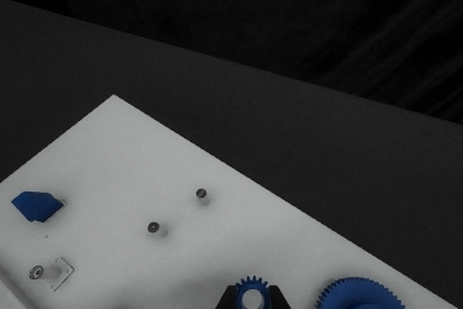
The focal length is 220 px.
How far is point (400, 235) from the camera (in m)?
0.177
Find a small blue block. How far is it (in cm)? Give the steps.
Pixel: (48, 204)
Endpoints: (27, 191), (49, 217)
Apparent span = √((49 - 27)² + (217 - 191)²) = 34 px
Physical span ≈ 2.6 cm
Depth = focal length · physical span / apparent span = 220 · 2.6 / 34 = 16.8 cm
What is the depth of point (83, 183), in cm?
18.5
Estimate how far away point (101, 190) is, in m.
0.182
